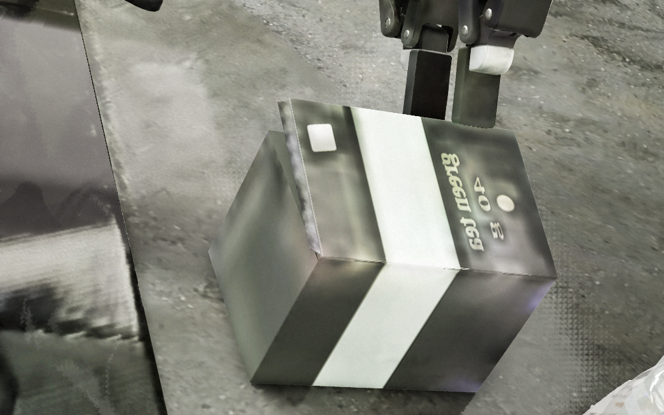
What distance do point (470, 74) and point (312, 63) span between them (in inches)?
9.34

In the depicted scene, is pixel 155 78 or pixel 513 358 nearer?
pixel 513 358

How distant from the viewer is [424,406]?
735mm

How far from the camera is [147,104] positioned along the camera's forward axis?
0.824 metres

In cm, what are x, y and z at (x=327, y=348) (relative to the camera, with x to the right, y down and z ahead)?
(-0.2, 6.6, 69.5)

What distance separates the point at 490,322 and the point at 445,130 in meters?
0.096

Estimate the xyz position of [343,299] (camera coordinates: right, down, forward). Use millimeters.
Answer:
(5, 42, 672)

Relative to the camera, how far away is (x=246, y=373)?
0.701 meters

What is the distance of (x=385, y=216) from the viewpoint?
676mm

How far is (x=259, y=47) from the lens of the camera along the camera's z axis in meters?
0.913

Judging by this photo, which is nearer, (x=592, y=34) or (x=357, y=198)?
(x=357, y=198)

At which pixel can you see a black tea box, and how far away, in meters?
(371, 213), 0.673 meters

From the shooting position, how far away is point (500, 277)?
0.694 m

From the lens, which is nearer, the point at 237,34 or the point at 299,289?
the point at 299,289

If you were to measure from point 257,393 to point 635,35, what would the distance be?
22.35 inches

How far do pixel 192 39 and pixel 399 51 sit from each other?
0.512ft

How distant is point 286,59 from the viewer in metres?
0.916

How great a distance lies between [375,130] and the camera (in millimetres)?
703
